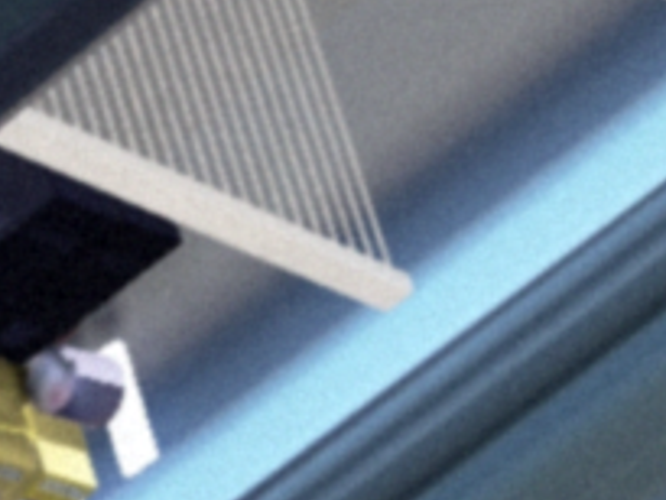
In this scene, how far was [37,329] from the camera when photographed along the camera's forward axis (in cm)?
437.2

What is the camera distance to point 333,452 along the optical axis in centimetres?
420.4

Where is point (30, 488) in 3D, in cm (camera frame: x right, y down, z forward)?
(-19.5, 15.4, 429.6)

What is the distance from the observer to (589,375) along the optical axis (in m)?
4.142

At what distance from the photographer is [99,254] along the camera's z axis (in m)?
4.321

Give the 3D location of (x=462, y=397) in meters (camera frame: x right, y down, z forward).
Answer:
(0.081, 0.092, 4.155)

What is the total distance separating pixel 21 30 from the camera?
143.34 inches

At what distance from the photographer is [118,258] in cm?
433.0

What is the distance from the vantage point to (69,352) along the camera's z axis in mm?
4306

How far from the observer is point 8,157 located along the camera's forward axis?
4.228 m
